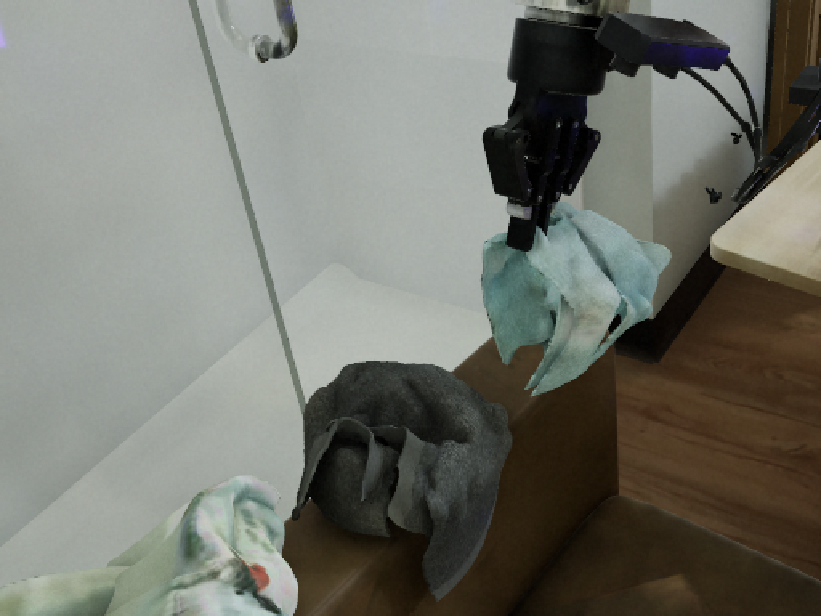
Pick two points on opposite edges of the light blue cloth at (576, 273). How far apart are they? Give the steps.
Real size ≈ 15.1 cm
Opposite edges: (494, 338), (628, 234)
Size in pixels = sqrt((628 - 494)^2 + (338 - 234)^2) = 170 px
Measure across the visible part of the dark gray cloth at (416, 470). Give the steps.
Real size ≈ 20.4 cm
Opposite edges: (304, 408), (492, 513)
Size in pixels = sqrt((492 - 304)^2 + (513 - 408)^2) = 215 px
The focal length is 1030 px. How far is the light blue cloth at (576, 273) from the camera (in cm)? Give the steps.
Distance from the camera = focal length * real size / size in pixels = 1030 * 15.1 / 170 = 91.5 cm
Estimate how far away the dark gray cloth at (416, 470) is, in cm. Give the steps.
Distance from the camera = focal length * real size / size in pixels = 1030 * 20.4 / 215 = 97.7 cm
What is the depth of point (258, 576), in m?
0.765
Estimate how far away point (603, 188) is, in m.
1.929
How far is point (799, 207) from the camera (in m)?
1.134
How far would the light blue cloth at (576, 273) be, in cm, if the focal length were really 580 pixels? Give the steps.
Distance from the camera = focal length * real size / size in pixels = 580 * 15.1 / 170 = 51.5 cm
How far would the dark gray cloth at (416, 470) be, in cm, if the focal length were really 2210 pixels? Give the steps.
Distance from the camera = focal length * real size / size in pixels = 2210 * 20.4 / 215 = 209.7 cm
